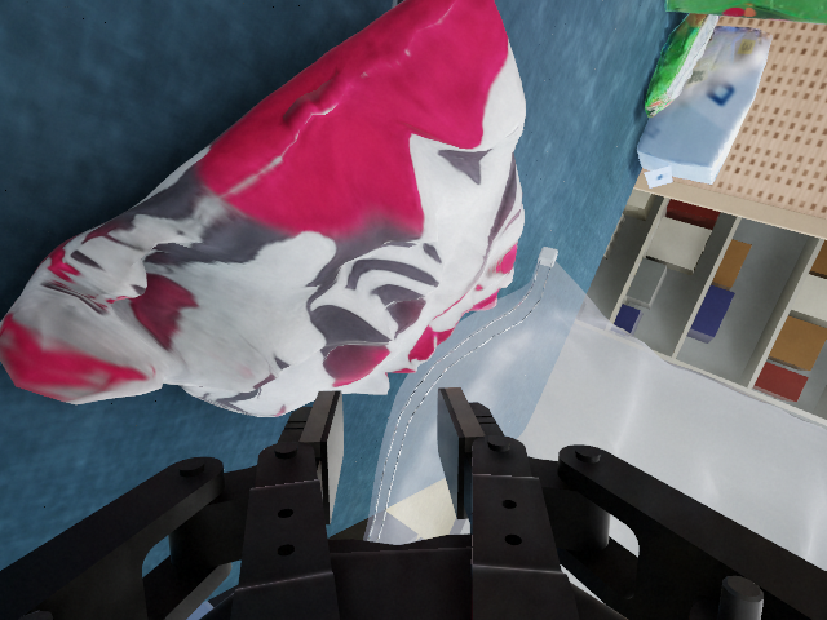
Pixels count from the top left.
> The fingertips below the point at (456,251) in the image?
Yes.
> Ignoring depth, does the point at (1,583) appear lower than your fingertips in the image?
Yes.
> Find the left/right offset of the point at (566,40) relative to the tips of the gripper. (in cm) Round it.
Right: 15 cm.
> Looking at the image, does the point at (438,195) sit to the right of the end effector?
Yes.
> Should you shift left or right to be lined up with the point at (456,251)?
Right.
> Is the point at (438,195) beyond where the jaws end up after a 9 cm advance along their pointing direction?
No.
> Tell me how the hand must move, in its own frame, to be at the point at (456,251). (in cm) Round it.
Right: 3 cm / up: 5 cm / forward: 8 cm.
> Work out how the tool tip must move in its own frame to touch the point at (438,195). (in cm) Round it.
Right: 2 cm / up: 7 cm / forward: 5 cm.
